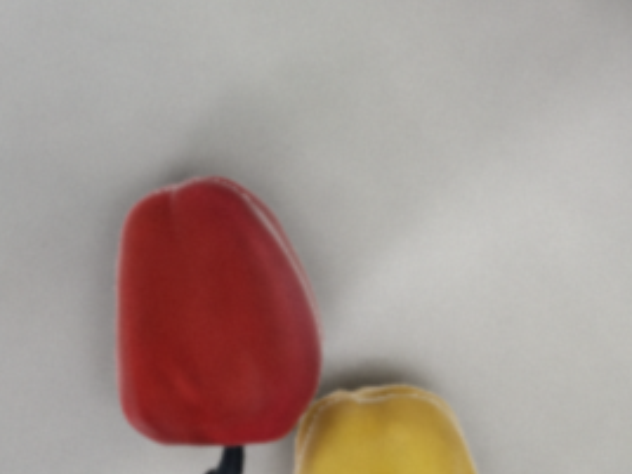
[INFO] estimated depth of the point at x=267, y=251: 14.4 inches
[INFO] the point at x=621, y=470 depth estimate: 16.8 inches
[INFO] the red bell pepper at x=251, y=340 observed depth: 14.1 inches
[INFO] distance camera to the point at x=430, y=152: 16.0 inches
